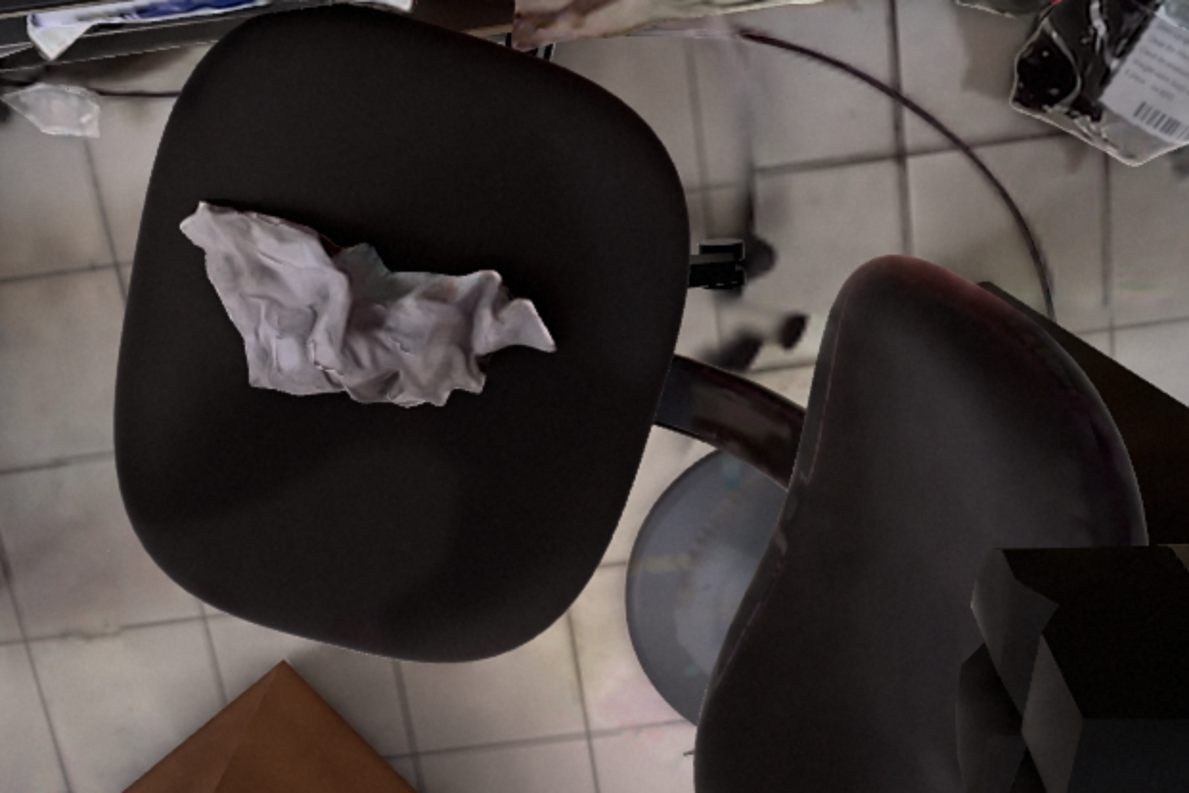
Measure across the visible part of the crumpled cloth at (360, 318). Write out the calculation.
Actual size ≈ 9.6 cm
Edge pixels: (344, 390), (376, 253)
Size in the image = sqrt((376 - 344)^2 + (390 - 253)^2) = 141 px
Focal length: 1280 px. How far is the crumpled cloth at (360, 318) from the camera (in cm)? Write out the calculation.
Depth = focal length * actual size / size in the image = 1280 * 9.6 / 141 = 87.1 cm
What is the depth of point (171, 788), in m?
1.39
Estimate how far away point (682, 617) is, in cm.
146.4
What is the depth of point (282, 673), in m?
1.49
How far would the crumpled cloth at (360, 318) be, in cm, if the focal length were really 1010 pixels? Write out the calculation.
Depth = focal length * actual size / size in the image = 1010 * 9.6 / 141 = 68.8 cm
